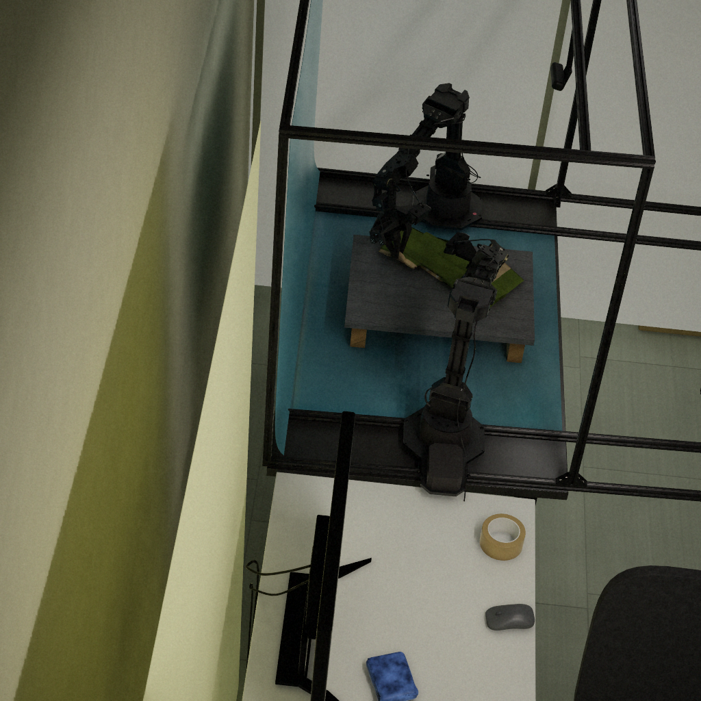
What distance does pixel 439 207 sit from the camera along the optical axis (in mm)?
4756

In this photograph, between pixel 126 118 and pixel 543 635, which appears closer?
pixel 126 118

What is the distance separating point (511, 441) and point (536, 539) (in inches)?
32.05

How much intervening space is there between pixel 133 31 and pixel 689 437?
3.01 m

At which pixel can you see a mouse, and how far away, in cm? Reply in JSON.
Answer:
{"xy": [514, 621], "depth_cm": 374.4}

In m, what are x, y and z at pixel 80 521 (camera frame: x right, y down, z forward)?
(-0.451, 0.285, 2.749)

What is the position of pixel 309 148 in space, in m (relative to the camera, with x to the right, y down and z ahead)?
(-0.113, -0.559, 4.551)

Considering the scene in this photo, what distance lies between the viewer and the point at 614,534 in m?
4.95

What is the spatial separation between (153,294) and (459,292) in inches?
33.05

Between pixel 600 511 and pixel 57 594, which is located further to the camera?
pixel 600 511

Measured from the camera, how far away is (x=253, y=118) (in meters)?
5.12

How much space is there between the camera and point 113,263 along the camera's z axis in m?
2.81

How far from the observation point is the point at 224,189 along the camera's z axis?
463.6 cm

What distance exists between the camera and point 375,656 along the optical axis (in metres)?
3.65

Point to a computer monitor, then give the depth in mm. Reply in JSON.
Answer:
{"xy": [317, 607], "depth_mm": 3512}

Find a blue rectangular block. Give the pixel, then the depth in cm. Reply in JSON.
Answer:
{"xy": [398, 682], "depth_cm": 359.9}

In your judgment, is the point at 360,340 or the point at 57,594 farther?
the point at 360,340

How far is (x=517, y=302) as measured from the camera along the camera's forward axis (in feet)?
14.47

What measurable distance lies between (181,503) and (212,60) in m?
1.17

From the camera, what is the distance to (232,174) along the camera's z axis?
4.84 meters

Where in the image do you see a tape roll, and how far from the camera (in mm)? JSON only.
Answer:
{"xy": [490, 549], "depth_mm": 3894}
